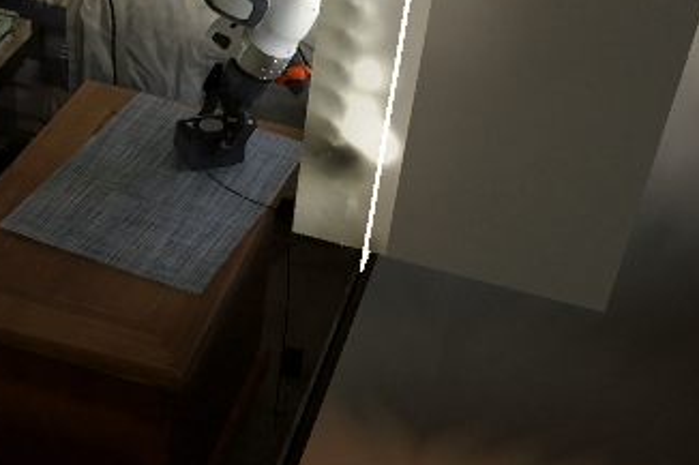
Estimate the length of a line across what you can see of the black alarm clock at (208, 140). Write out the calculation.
Actual span ≈ 8.8 cm
Edges: (205, 115), (212, 168)
Span in the image = sqrt((212 - 205)^2 + (168 - 115)^2) = 53 px
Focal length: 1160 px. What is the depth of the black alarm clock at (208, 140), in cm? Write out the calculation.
Distance = focal length * actual span / span in the image = 1160 * 8.8 / 53 = 192.6 cm
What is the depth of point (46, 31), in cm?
244.9
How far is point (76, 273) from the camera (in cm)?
165.7
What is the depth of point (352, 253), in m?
2.763
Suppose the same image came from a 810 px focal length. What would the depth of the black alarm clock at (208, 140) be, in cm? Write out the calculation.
Distance = focal length * actual span / span in the image = 810 * 8.8 / 53 = 134.5 cm
